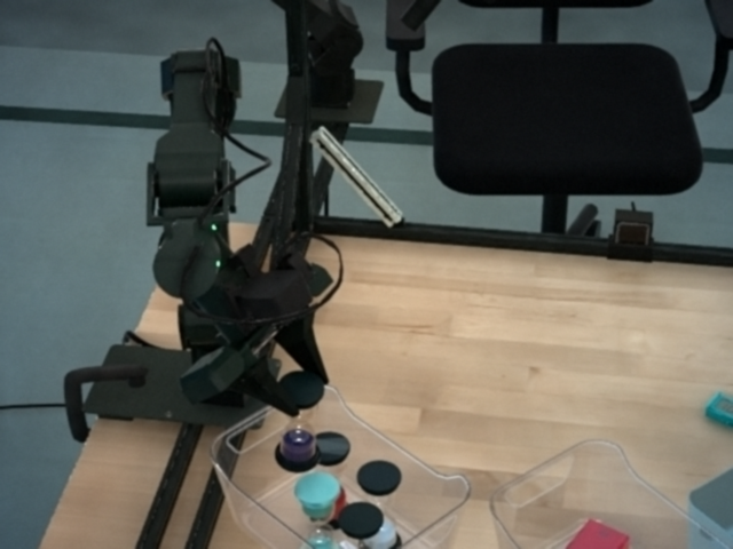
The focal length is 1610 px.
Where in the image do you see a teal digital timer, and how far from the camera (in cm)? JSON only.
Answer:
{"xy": [717, 410], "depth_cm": 186.6}

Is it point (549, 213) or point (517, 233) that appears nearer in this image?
point (517, 233)

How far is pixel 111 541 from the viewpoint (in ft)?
5.669

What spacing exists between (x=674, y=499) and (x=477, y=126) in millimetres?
1260

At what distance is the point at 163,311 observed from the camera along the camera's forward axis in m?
2.058

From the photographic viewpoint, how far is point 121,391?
1.893 metres

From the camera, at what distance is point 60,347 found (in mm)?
3235

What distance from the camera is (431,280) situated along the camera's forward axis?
2.104 metres

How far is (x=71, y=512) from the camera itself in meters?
1.764

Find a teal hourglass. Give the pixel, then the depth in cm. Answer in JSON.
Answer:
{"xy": [318, 487], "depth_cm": 163.1}

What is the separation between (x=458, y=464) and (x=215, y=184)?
0.502 metres

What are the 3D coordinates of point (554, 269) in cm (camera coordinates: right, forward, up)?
(24.8, 212.1, 0.7)

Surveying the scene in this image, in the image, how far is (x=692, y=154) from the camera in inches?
111.16

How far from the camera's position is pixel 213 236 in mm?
1477

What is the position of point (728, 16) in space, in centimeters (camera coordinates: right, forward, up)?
(63.8, 283.8, 45.5)

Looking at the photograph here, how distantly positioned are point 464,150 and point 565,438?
3.523 ft

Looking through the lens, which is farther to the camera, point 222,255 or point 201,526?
point 201,526

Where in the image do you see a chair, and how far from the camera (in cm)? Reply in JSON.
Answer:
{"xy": [640, 129], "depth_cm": 289.2}

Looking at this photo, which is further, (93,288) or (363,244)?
(93,288)

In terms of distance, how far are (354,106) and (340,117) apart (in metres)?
0.036
